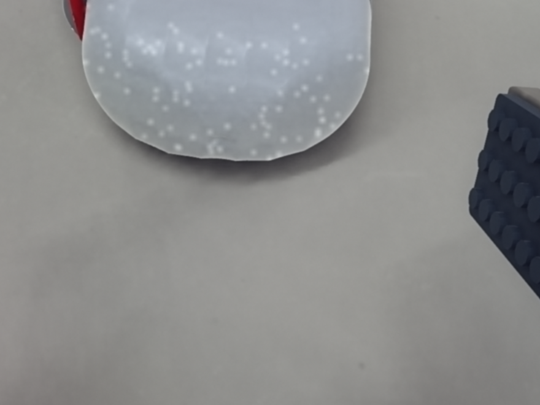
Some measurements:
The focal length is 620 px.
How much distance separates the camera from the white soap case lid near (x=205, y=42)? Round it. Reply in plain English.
Estimated at 12 cm.
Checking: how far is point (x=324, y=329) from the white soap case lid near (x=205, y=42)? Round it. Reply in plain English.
Somewhere around 7 cm.
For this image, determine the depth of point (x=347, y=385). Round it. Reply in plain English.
Looks like 14 cm.
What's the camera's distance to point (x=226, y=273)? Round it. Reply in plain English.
It's 15 cm away.
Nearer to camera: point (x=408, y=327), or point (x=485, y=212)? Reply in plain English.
That would be point (x=485, y=212).
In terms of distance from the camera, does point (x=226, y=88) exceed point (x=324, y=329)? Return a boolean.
false
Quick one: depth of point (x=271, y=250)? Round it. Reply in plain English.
Roughly 15 cm from the viewpoint.
